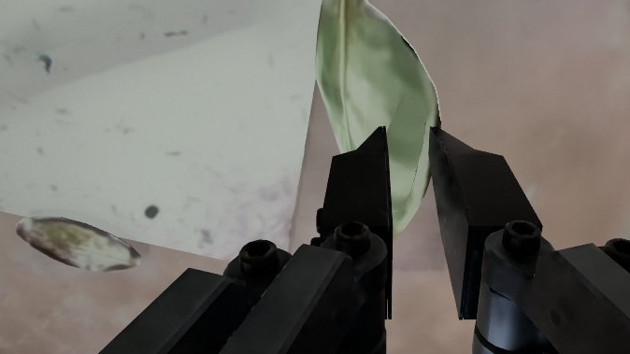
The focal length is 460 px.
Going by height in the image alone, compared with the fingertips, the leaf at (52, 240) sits lower.
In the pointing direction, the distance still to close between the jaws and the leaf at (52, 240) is 2.9in.
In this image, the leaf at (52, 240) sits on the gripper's left.
